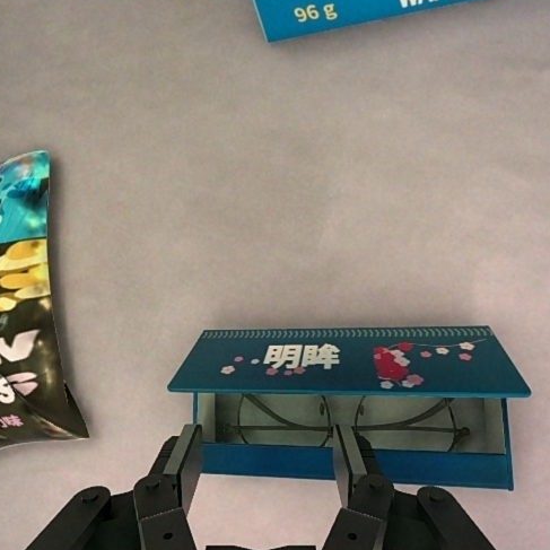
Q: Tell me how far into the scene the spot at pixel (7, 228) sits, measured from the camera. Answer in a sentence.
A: The depth of the spot at pixel (7, 228) is 26.8cm.
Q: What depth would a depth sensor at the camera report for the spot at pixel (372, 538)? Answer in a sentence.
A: The distance from the camera to the spot at pixel (372, 538) is 10.9cm.
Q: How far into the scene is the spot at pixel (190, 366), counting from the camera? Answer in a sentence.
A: From the lens, the spot at pixel (190, 366) is about 20.6cm away.
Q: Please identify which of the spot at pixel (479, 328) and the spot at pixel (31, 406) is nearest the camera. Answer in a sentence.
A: Of the spot at pixel (479, 328) and the spot at pixel (31, 406), the camera is closer to the spot at pixel (479, 328).
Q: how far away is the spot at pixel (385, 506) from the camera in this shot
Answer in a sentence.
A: Along the camera's viewing axis, the spot at pixel (385, 506) is 12.7cm out.
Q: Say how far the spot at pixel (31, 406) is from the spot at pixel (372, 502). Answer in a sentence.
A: The spot at pixel (31, 406) and the spot at pixel (372, 502) sit about 21.6cm from each other.
